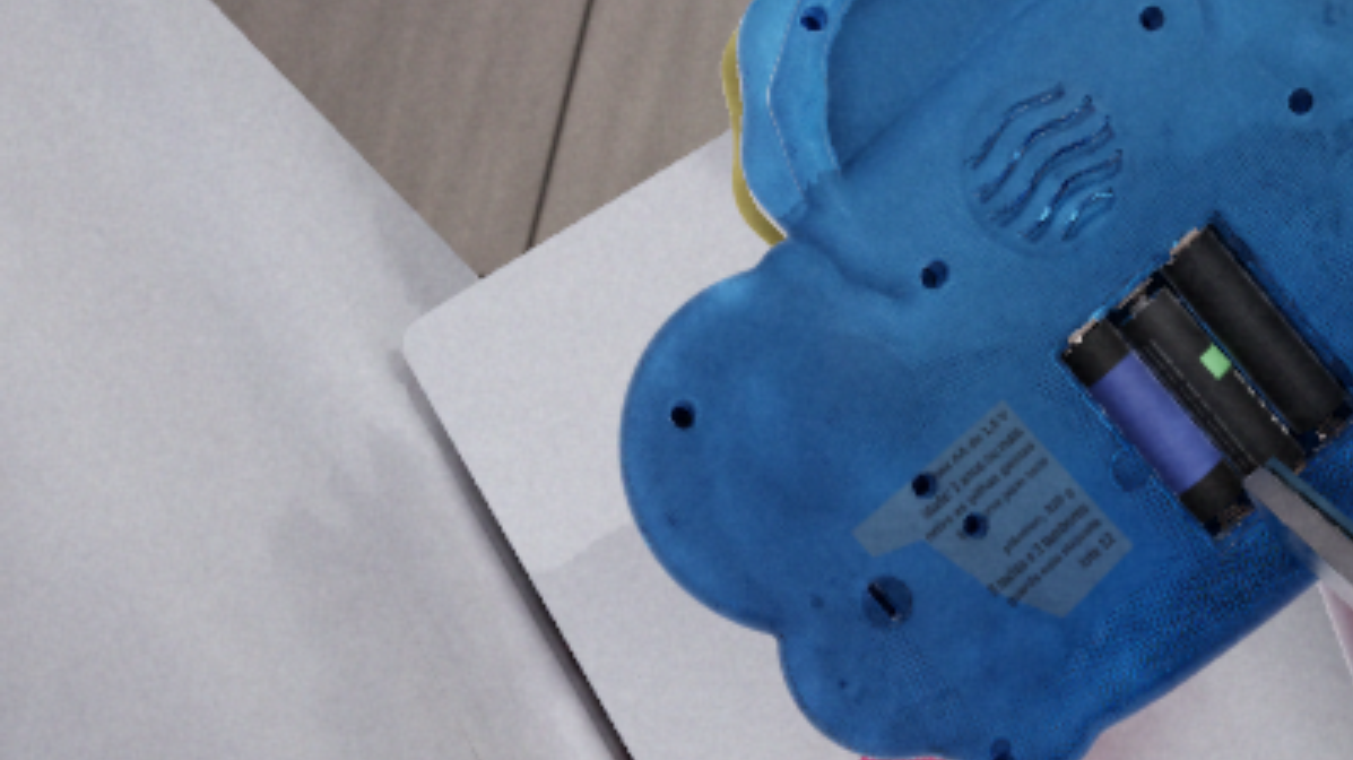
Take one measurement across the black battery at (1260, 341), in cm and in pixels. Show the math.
Real size ≈ 4.9 cm
Edge pixels: (1183, 249), (1325, 418)
Size in the image = √((1325 − 1183)² + (418 − 249)²) = 221 px
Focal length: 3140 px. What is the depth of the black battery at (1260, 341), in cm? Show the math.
Distance = focal length × real size ÷ size in the image = 3140 × 4.9 ÷ 221 = 69.6 cm
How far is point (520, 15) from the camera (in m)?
2.258
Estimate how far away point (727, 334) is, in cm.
67.5
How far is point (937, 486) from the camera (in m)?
0.684
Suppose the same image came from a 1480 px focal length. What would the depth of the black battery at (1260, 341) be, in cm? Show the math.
Distance = focal length × real size ÷ size in the image = 1480 × 4.9 ÷ 221 = 32.8 cm
